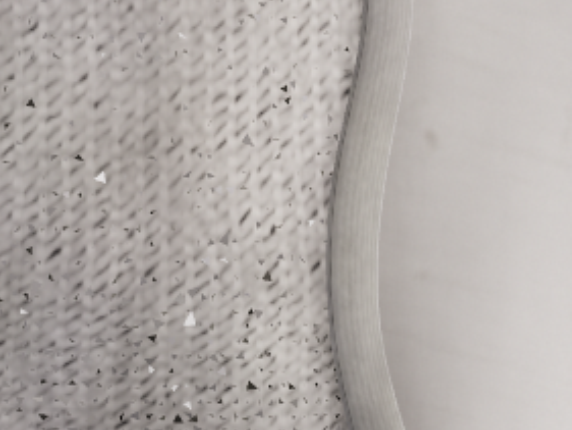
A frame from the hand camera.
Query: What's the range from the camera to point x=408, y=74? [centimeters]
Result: 17.2 centimeters.
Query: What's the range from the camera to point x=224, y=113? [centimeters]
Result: 14.9 centimeters.
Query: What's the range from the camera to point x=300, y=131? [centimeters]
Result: 15.1 centimeters.
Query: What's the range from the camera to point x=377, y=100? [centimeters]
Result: 14.9 centimeters.
